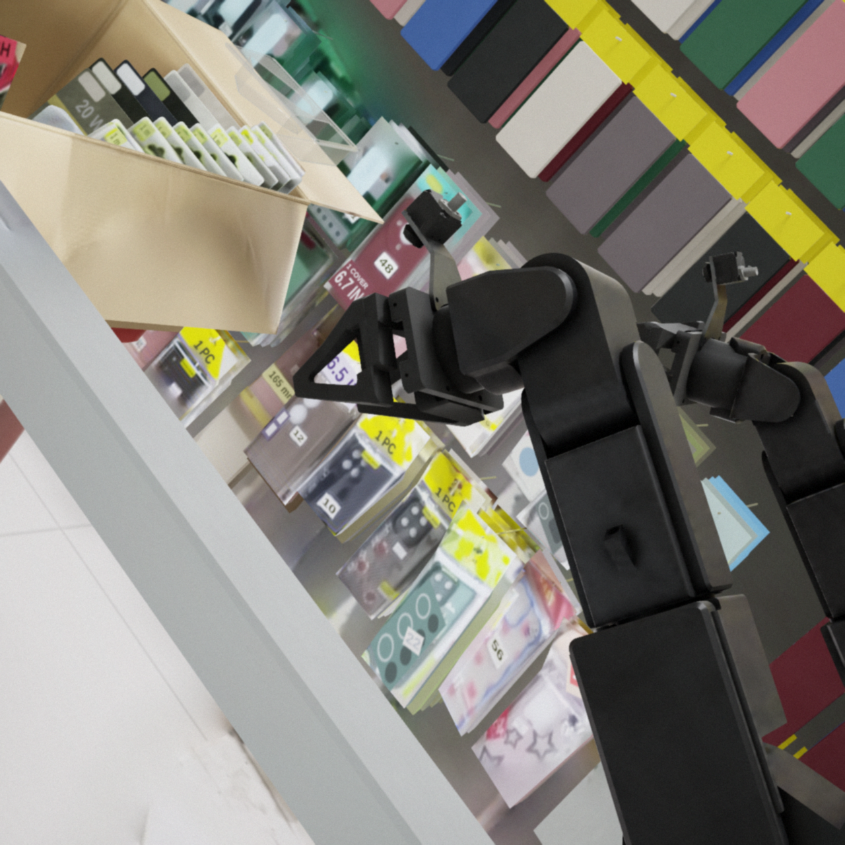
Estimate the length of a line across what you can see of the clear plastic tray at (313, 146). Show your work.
Physical size: about 16.3 cm
Opposite edges: (225, 43), (337, 164)
Apparent size = sqrt((337 - 225)^2 + (164 - 43)^2) = 165 px
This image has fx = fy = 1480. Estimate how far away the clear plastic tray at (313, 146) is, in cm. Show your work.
Depth = focal length * physical size / apparent size = 1480 * 16.3 / 165 = 146.2 cm
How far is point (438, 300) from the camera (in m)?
0.917
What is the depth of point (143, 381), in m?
0.572
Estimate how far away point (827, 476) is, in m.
1.226
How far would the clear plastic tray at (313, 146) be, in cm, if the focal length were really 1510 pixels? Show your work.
Depth = focal length * physical size / apparent size = 1510 * 16.3 / 165 = 149.2 cm
